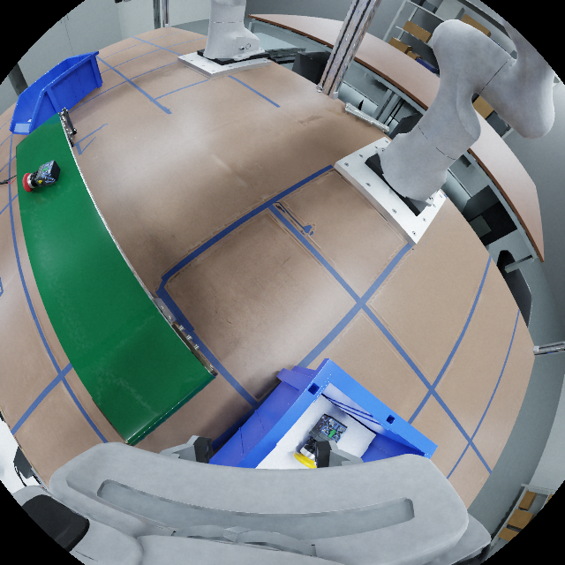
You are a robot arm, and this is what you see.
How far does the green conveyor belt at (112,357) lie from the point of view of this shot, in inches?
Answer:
9.1 in
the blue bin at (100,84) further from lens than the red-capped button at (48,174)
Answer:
yes
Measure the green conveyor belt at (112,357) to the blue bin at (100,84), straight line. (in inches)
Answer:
35.4 in
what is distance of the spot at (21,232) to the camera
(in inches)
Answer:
11.3 in
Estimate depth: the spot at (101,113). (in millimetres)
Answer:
408 mm
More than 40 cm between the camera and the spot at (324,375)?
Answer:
no
